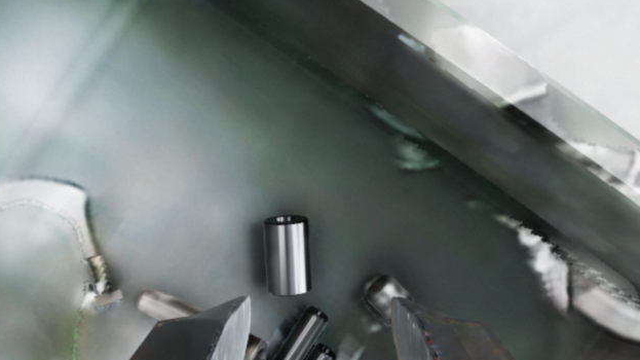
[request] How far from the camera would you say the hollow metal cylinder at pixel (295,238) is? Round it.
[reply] The hollow metal cylinder at pixel (295,238) sits about 19 cm away.
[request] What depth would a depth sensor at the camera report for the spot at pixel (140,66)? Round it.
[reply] I'd estimate 20 cm.
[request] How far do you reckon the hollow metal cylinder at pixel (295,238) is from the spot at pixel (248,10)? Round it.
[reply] That's roughly 8 cm.
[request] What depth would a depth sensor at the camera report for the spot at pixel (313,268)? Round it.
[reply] About 21 cm from the camera.
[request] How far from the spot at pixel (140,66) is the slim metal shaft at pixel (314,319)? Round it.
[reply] Looks like 11 cm.
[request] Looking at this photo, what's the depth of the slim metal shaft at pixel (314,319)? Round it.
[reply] Close to 20 cm.
